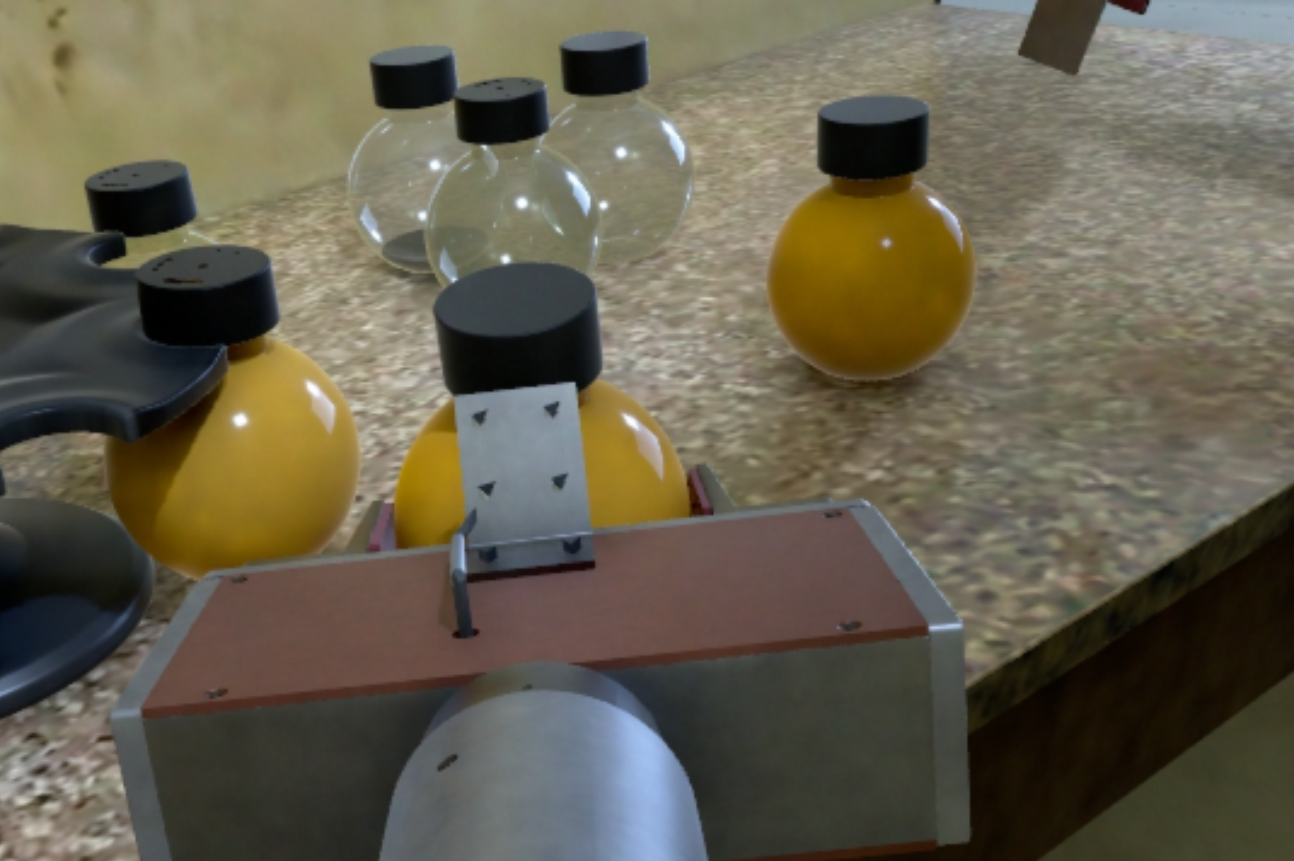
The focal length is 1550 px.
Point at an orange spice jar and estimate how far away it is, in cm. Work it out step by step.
Position in the image: (879, 284)
Edge pixels: (766, 276), (977, 276)
Apparent size = 977 − 766 = 211 px
Physical size ≈ 8.0 cm
Depth = focal length × physical size / apparent size = 1550 × 8.0 / 211 = 58.8 cm
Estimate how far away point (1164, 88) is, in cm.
93.9
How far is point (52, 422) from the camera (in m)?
0.42
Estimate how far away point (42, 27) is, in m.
0.81
